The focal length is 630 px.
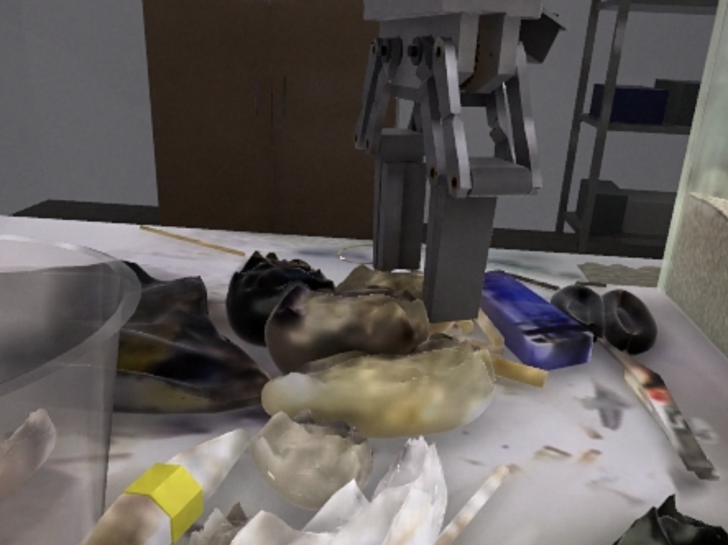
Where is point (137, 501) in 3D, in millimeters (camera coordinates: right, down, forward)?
(-58, 59, 162)

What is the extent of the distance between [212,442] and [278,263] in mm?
119

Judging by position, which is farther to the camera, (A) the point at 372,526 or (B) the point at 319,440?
(B) the point at 319,440

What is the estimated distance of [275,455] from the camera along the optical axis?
0.186m

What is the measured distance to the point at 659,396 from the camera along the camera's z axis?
24.7 cm

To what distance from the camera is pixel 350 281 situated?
0.297 meters

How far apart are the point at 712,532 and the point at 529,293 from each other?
0.167 metres

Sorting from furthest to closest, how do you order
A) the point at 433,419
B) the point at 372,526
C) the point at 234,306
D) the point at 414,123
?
1. the point at 414,123
2. the point at 234,306
3. the point at 433,419
4. the point at 372,526

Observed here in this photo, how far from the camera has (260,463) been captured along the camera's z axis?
0.189 m

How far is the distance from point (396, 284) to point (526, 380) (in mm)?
72

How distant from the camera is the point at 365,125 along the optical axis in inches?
12.71

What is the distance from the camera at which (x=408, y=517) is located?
5.92 inches

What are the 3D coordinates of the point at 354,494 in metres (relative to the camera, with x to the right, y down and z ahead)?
(-0.003, 0.061, 0.172)

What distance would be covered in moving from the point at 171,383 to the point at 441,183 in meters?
0.122

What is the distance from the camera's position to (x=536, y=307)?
305 mm

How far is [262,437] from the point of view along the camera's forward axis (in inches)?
7.55

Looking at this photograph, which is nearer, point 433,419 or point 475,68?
point 433,419
